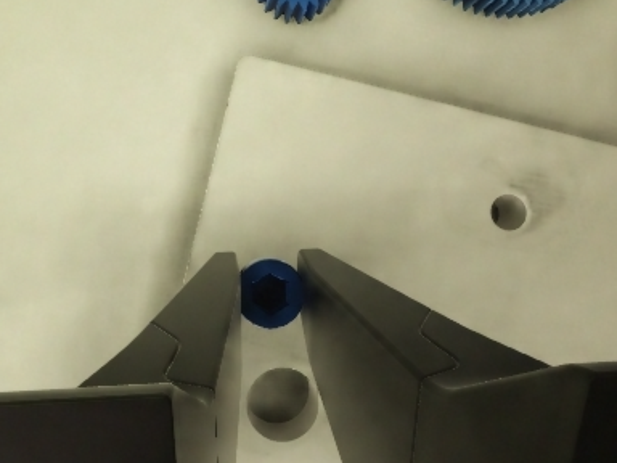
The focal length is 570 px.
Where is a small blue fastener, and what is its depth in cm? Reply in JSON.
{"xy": [259, 298], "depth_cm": 10.9}
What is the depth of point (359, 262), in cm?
14.1
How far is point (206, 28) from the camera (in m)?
0.158
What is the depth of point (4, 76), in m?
0.155
